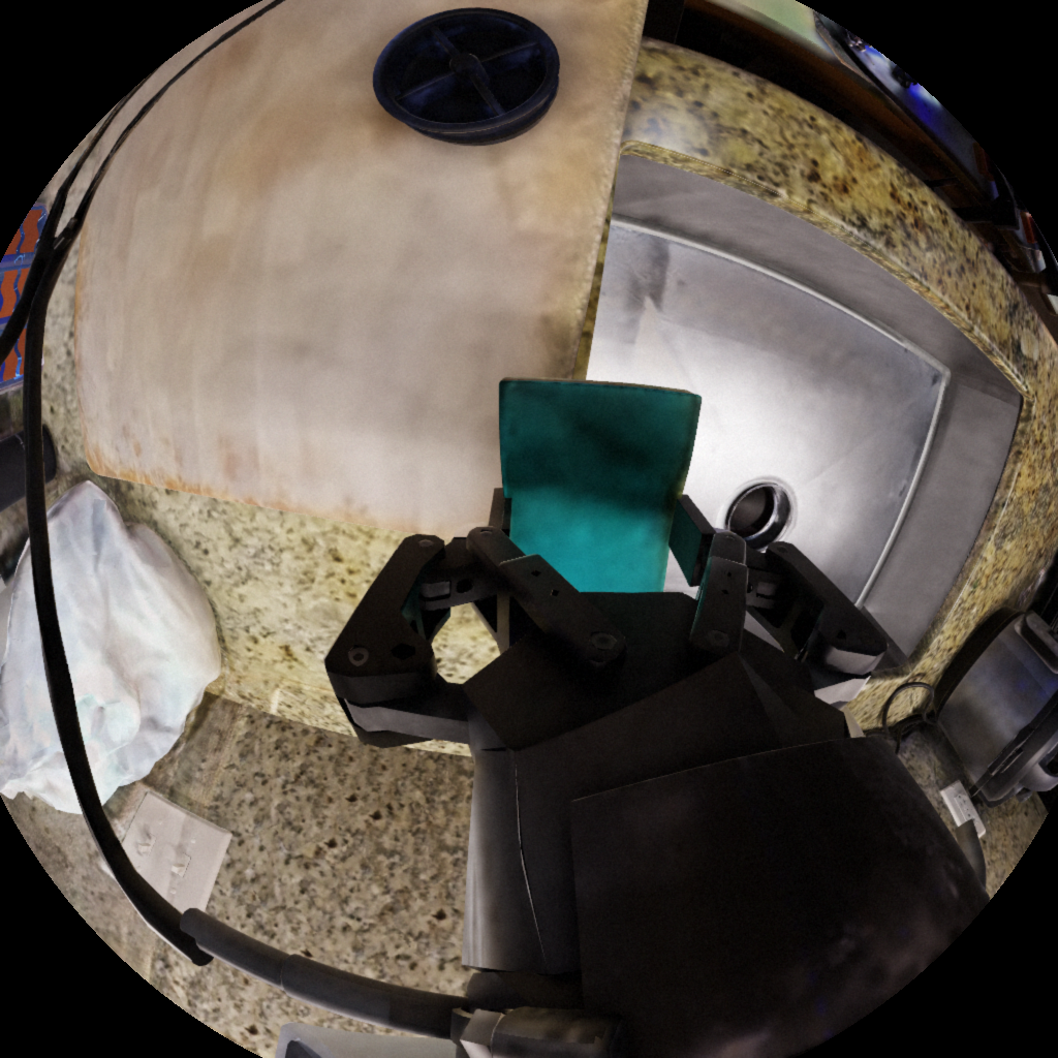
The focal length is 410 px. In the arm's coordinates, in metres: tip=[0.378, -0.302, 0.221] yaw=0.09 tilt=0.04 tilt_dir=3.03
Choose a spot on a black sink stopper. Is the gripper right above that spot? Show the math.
Black sink stopper: at (467, 74)
Where the gripper would land: (558, 410)
Offset right in the image: about -0.057 m
Offset up in the image: about 0.197 m
Image right, in the arm's axes = (cos(yaw), sin(yaw)) = (cos(0.09), sin(0.09)) = (0.996, 0.090)
Image up, in the arm's axes = (-sin(yaw), cos(yaw)) = (-0.090, 0.996)
Move = offset right * image right + offset up * image up = -0.057 * (0.996, 0.090) + 0.197 * (-0.090, 0.996) = (-0.075, 0.191) m
New position = tip + move = (0.378, -0.302) + (-0.075, 0.191) = (0.303, -0.111) m
Length of the move = sqrt((-0.075)^2 + 0.191^2) = 0.205 m
Lined up (within 0.02 m)? 0.205 >= 0.02, so no
